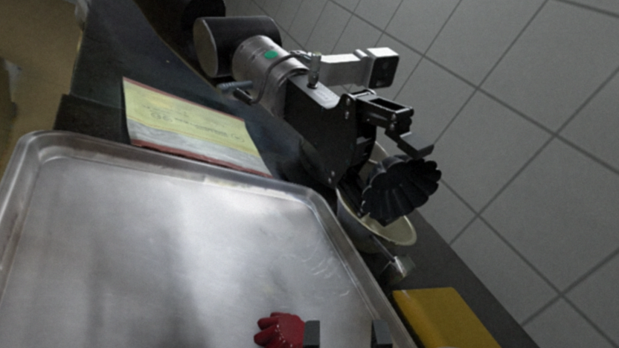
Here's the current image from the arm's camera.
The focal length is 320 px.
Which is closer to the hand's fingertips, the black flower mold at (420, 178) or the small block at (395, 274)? black flower mold
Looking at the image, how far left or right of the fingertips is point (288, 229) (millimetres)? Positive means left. 71
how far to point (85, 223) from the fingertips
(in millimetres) 299
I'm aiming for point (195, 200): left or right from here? left
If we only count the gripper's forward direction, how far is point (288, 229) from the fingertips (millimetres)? 323
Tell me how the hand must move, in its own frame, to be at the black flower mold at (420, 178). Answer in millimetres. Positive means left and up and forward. [-66, 60, 108]
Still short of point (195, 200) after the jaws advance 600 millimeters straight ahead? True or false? false
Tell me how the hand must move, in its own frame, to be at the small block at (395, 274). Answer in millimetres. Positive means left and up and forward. [-97, -145, 303]
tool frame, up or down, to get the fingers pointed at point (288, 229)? down
